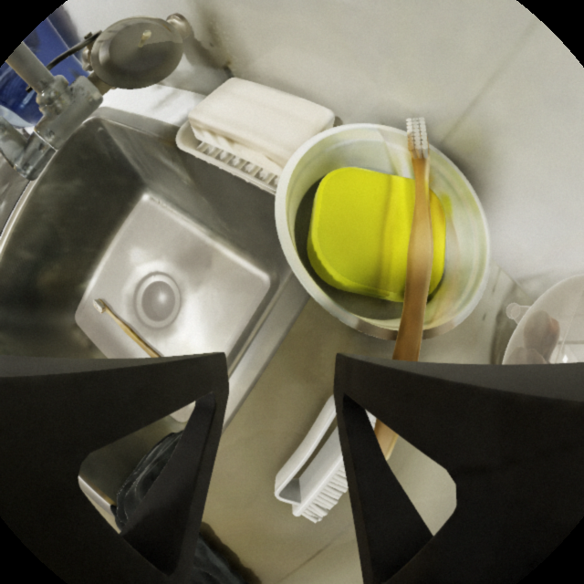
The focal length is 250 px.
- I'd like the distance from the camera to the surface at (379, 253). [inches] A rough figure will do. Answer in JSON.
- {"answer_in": 5}
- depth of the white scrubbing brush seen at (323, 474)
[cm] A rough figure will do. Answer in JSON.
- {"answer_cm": 13}
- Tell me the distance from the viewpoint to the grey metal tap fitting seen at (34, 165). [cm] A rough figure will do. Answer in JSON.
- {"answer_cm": 9}
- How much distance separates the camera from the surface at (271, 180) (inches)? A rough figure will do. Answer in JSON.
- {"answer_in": 7}
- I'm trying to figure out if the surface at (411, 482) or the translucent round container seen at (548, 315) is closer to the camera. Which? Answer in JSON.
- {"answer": "translucent round container seen at (548, 315)"}
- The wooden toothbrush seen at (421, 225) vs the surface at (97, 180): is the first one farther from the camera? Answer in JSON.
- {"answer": false}
